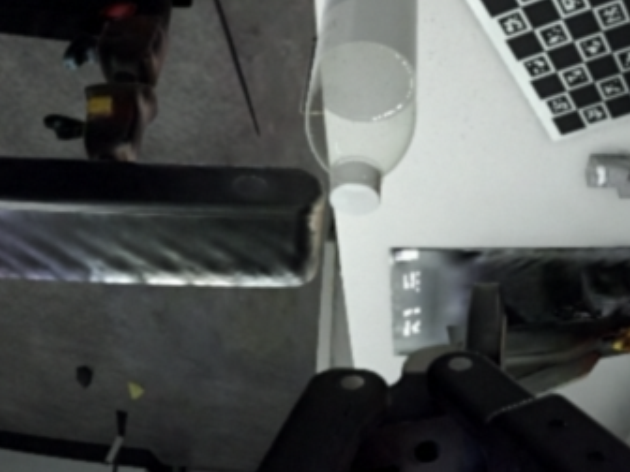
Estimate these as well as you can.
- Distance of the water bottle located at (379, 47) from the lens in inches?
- about 17.0 inches
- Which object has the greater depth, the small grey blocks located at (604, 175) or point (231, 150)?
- point (231, 150)
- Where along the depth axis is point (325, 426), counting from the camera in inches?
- about 4.2 inches
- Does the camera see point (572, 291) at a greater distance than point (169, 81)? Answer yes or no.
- no
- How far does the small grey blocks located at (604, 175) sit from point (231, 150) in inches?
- about 57.9 inches
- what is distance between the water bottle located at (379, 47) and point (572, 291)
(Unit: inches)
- about 26.7 inches
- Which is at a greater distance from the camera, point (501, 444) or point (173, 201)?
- point (173, 201)
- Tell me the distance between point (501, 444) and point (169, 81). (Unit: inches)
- about 74.7 inches
